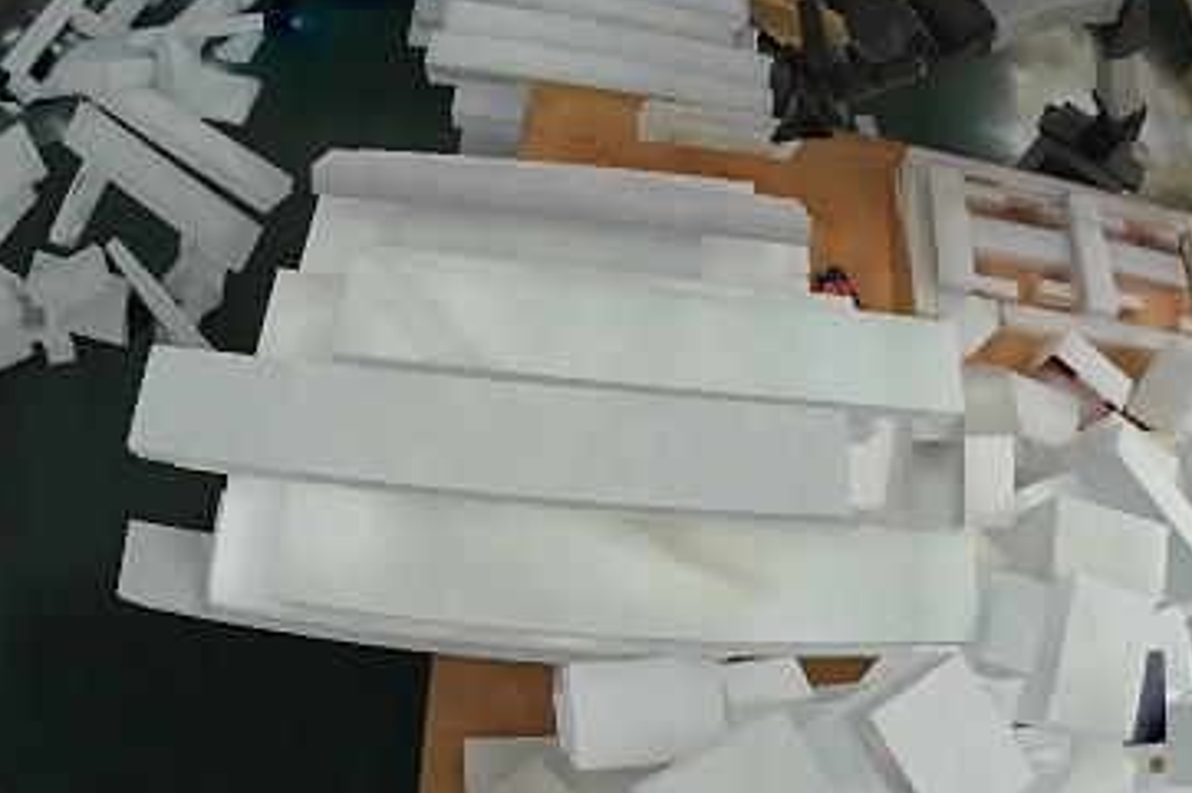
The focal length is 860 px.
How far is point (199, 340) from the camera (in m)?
1.24
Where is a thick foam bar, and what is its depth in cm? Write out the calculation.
Location: (462, 18)
Edges: (444, 12), (770, 70)
Span in the image = sqrt((770 - 444)^2 + (70 - 12)^2) = 331 px
Real span ≈ 47.6 cm
Distance from the camera = focal length * real span / span in the image = 860 * 47.6 / 331 = 123.7 cm
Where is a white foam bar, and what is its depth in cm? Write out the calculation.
Location: (745, 136)
Edges: (638, 118), (770, 136)
Span in the image = sqrt((770 - 638)^2 + (136 - 118)^2) = 133 px
Real span ≈ 16.1 cm
Distance from the camera = focal length * real span / span in the image = 860 * 16.1 / 133 = 104.1 cm
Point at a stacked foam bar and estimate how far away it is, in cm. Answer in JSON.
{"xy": [413, 551], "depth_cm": 51.8}
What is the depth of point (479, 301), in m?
0.62
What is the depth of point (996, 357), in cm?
106.4
